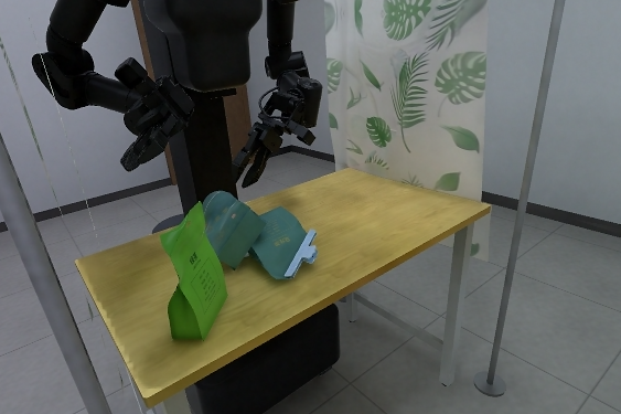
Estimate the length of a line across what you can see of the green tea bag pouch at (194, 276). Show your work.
Physical size: about 23.5 cm
Edge pixels: (188, 212), (201, 338)
Size in pixels = sqrt((201 - 188)^2 + (338 - 212)^2) = 127 px
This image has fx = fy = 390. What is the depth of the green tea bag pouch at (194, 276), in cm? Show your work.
Depth = focal length * physical size / size in pixels = 390 * 23.5 / 127 = 72.2 cm
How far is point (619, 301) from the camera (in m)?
1.822
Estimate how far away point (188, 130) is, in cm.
117.3
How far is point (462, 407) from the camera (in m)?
1.383
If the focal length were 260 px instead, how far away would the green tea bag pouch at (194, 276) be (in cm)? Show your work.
Depth = focal length * physical size / size in pixels = 260 * 23.5 / 127 = 48.1 cm
